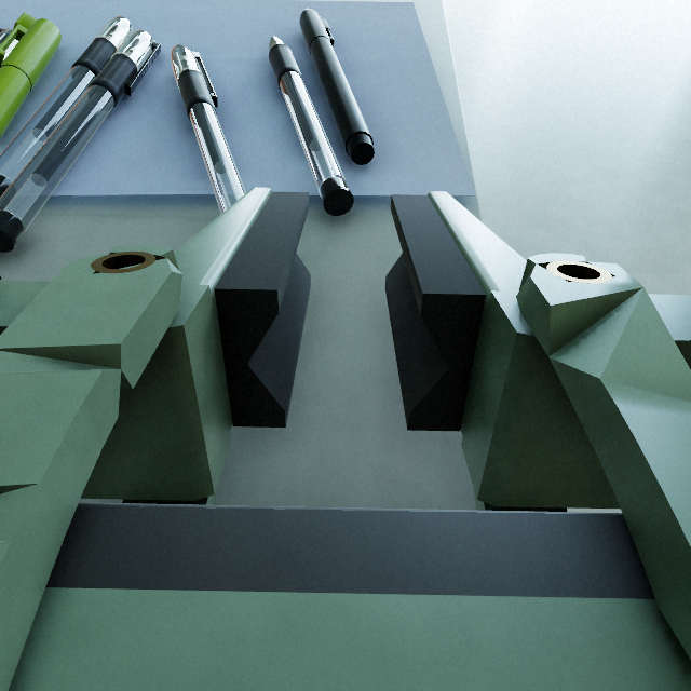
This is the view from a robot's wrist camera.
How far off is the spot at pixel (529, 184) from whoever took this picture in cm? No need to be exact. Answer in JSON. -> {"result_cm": 102}
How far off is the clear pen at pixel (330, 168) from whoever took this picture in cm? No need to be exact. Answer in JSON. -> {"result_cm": 15}
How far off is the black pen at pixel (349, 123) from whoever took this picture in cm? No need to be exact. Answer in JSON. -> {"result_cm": 17}
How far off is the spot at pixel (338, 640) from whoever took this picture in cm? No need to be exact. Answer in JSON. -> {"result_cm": 2}
